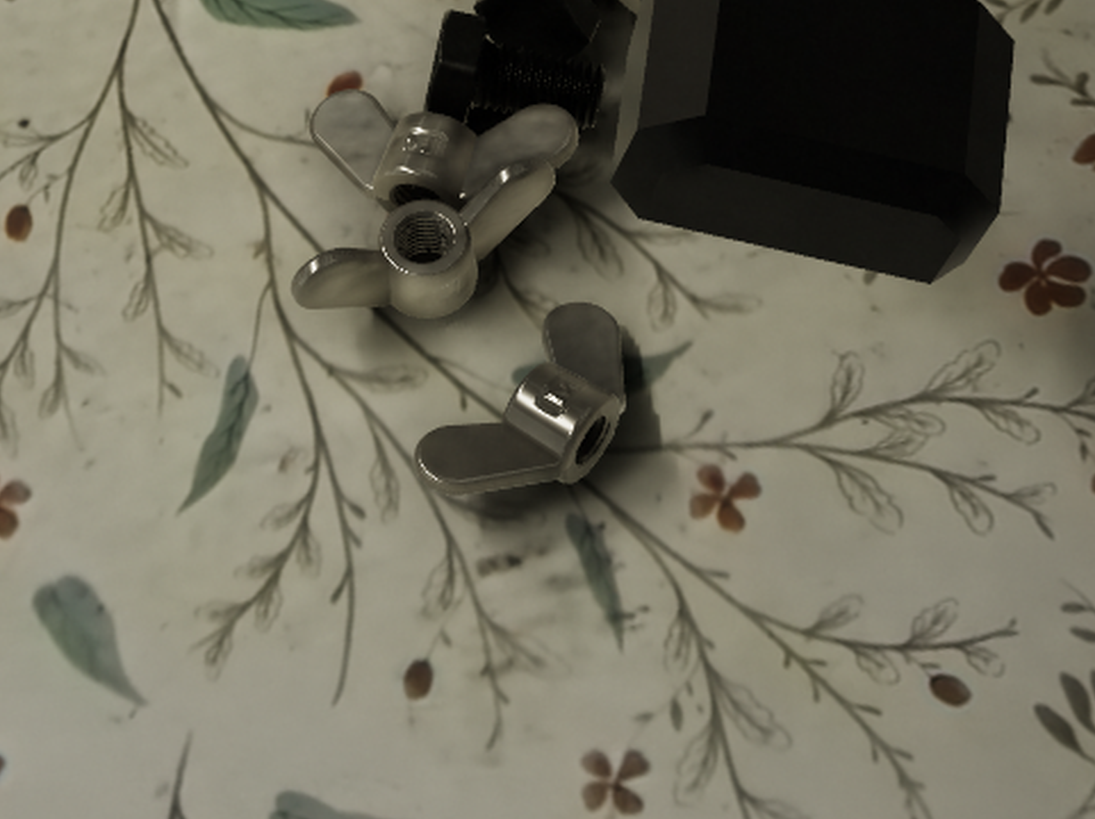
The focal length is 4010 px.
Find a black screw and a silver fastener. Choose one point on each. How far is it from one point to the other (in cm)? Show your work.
Black screw: at (504, 71), depth ~ 79.6 cm
Silver fastener: at (547, 442), depth ~ 75.8 cm
Offset in the image plane ~ 7.4 cm
Depth offset = 79.6 - 75.8 = 3.8 cm
Total distance = sqrt(offset in the image plane**2 + depth offset**2) = sqrt(7.4**2 + 3.8**2) = 8.3 cm
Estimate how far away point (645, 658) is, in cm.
75.4
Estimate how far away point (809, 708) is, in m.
0.75
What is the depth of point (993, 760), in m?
0.74
